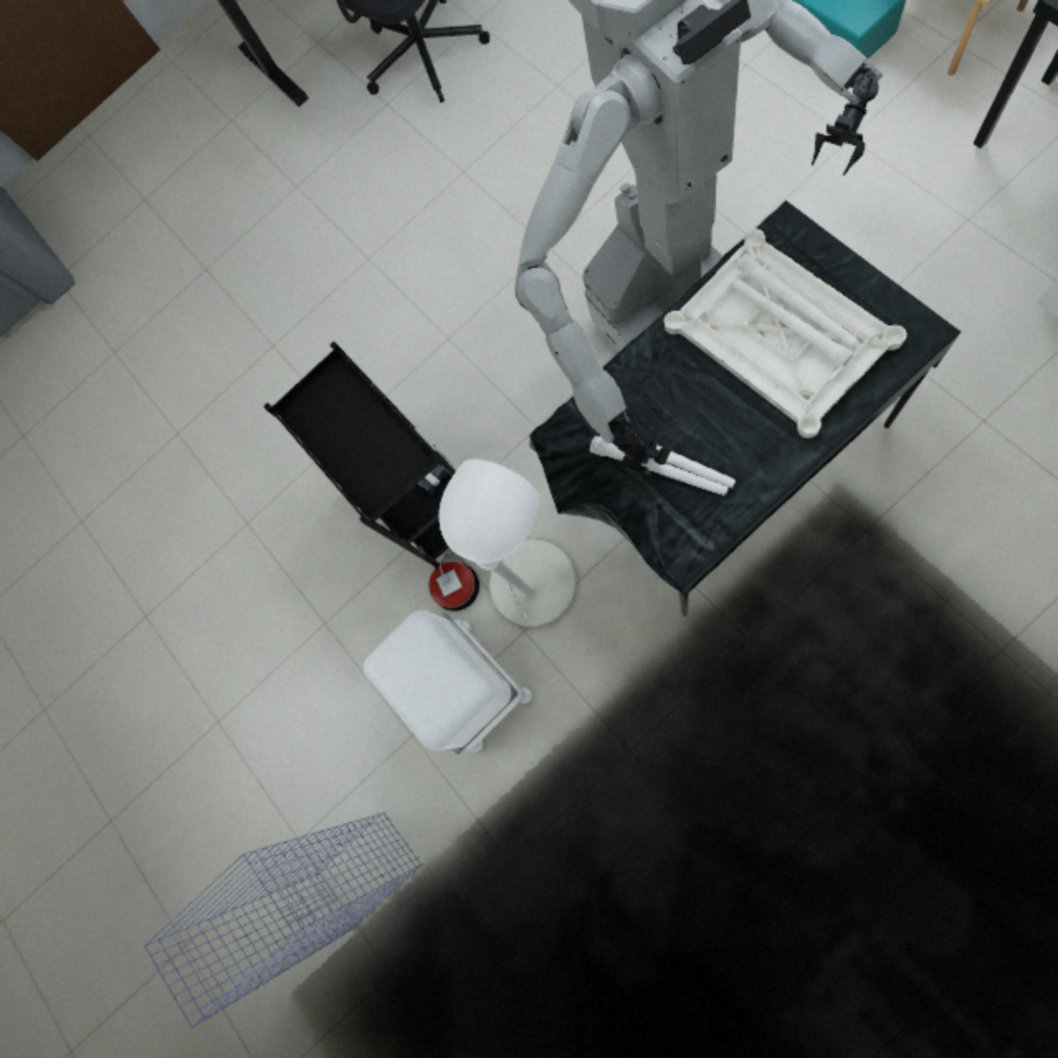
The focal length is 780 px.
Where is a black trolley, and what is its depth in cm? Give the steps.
Position in the image: (323, 400)
Opposite edges: (341, 494), (414, 426)
Size in pixels = sqrt((414 - 341)^2 + (494 - 426)^2) = 100 px
Real size ≈ 32.5 cm
Distance from the camera = focal length * real size / size in pixels = 780 * 32.5 / 100 = 253.5 cm
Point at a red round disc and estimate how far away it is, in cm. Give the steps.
Position in the image: (457, 594)
Opposite edges: (433, 568), (472, 601)
Size in pixels = sqrt((472 - 433)^2 + (601 - 568)^2) = 51 px
Real size ≈ 20.4 cm
Distance from the camera = focal length * real size / size in pixels = 780 * 20.4 / 51 = 312.0 cm
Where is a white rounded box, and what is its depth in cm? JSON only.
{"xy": [435, 662], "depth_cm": 251.9}
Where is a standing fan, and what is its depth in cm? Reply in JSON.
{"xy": [486, 534], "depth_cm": 216.4}
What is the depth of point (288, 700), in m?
3.183
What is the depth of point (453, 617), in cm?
312.5
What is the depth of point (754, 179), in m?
3.316
